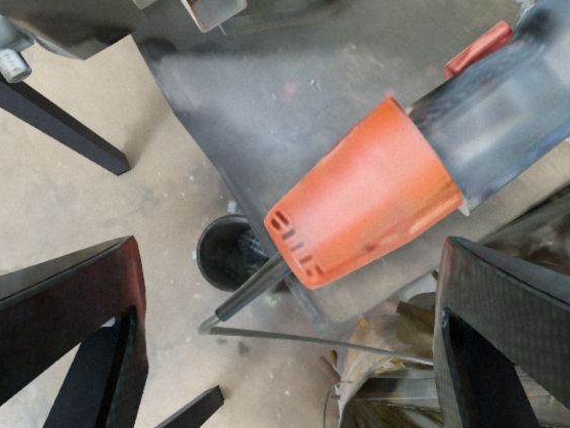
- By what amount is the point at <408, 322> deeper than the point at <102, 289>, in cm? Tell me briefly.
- About 69.9cm.
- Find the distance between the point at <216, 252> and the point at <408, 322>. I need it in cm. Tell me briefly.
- approx 54.7cm
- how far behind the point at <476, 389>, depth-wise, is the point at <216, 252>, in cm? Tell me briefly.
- Around 111.8cm, I think.
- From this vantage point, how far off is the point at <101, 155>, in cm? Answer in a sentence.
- I'd estimate 118.9cm.
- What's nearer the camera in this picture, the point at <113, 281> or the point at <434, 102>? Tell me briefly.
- The point at <113, 281>, by the look of it.
